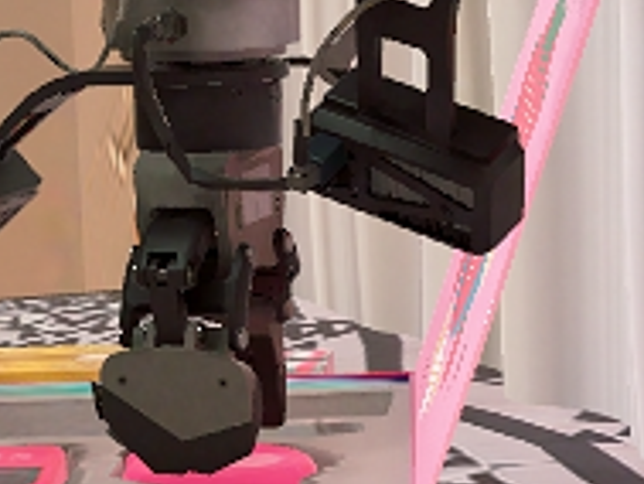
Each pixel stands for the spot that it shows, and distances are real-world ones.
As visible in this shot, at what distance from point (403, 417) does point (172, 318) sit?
0.18 m

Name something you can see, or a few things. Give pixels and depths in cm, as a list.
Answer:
- pink sharpener [49, 472]: 126.4 cm

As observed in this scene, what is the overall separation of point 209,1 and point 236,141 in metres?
0.06

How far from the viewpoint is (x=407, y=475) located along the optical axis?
1.25 meters

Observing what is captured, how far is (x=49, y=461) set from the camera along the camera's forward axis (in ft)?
4.20

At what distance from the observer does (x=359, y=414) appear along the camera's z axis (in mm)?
1421

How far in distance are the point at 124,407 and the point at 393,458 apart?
0.383 ft

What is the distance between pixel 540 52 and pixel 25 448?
0.853 feet

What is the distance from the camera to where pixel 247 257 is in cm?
123.0

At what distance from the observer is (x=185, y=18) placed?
1.21m

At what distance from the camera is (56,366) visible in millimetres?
1698

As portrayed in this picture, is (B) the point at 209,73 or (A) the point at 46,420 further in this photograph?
(A) the point at 46,420

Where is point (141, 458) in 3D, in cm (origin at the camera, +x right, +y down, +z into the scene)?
(-6.8, 8.2, 123.3)

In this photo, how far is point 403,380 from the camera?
1.43 m

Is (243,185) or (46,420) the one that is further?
(46,420)

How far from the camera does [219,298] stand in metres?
1.22

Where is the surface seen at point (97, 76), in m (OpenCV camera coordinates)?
(-0.085, -0.062, 1.232)
